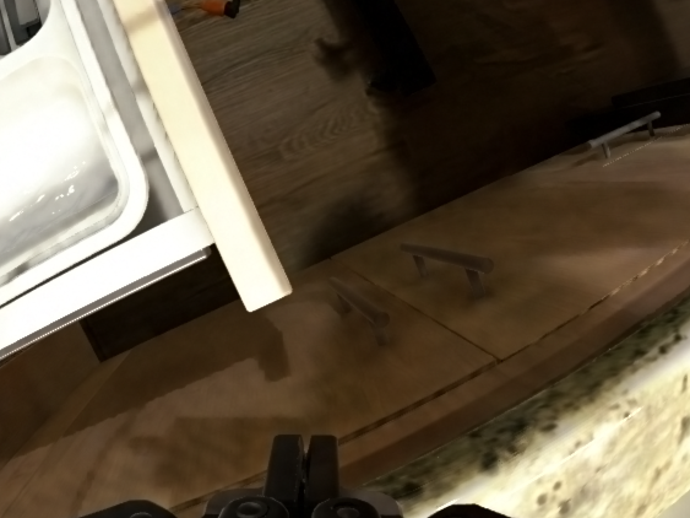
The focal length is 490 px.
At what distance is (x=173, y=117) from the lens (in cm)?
15.8

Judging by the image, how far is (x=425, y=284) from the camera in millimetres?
485

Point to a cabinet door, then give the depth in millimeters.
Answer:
(509, 263), 434 millimeters

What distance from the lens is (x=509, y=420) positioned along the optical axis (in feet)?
0.576

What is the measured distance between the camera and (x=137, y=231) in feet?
0.756

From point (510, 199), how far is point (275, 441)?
2.197ft

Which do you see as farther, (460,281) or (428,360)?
(460,281)

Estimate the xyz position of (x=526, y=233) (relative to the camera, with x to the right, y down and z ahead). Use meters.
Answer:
(0.195, -0.027, 0.501)

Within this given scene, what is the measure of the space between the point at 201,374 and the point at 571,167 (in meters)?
0.666

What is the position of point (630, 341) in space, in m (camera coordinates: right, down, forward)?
(0.126, 0.035, 0.187)

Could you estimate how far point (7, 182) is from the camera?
0.693 feet

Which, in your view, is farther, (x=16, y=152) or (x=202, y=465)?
(x=202, y=465)

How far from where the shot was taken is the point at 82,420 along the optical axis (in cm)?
49.0

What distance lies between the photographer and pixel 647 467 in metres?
0.170

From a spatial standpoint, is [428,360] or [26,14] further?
[428,360]

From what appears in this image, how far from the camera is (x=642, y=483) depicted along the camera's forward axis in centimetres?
17.1

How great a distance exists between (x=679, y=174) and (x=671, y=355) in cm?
38.5

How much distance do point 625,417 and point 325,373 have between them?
23.7 cm
